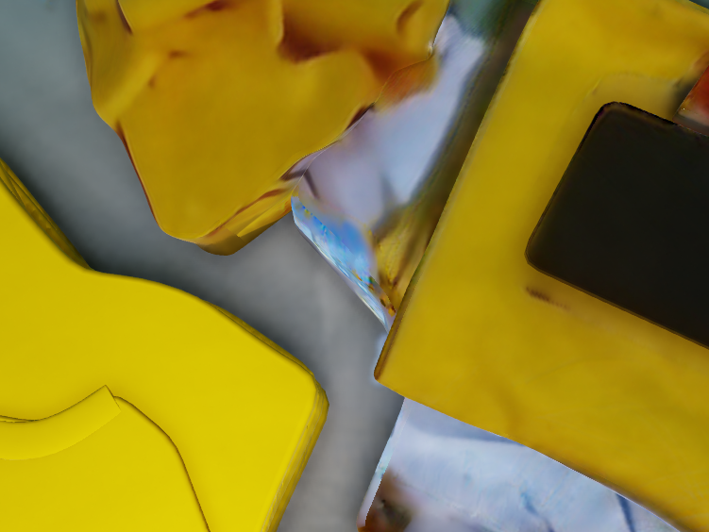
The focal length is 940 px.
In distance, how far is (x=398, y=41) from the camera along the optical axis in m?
0.39

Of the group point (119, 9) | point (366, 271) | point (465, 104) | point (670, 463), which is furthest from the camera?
point (119, 9)

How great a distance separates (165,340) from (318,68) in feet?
0.42

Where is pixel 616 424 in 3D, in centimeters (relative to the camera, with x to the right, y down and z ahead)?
(9.1, 5.5, 32.5)

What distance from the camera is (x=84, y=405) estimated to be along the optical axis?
0.37m

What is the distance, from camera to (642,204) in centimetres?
32.4

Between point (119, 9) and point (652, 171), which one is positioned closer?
point (652, 171)

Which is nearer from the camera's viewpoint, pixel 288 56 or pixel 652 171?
pixel 652 171

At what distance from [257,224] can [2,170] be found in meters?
0.12

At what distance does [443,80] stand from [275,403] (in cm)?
14.6

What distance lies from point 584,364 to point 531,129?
0.09m

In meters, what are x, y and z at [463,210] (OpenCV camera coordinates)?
(0.039, -0.020, 0.337)

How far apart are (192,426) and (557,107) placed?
0.19m

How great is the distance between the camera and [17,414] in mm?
382

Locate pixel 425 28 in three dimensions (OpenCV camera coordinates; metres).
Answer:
(0.029, -0.097, 0.384)

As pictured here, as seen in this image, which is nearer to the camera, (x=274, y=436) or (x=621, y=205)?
(x=621, y=205)

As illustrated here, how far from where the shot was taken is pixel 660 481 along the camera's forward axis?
1.062 feet

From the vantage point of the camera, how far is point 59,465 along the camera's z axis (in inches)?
14.56

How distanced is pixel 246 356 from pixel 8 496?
0.11m

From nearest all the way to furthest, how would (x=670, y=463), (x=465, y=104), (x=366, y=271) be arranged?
(x=670, y=463)
(x=465, y=104)
(x=366, y=271)

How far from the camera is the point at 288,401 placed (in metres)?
0.38

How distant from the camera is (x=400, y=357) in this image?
1.106 feet

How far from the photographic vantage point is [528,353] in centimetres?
32.7
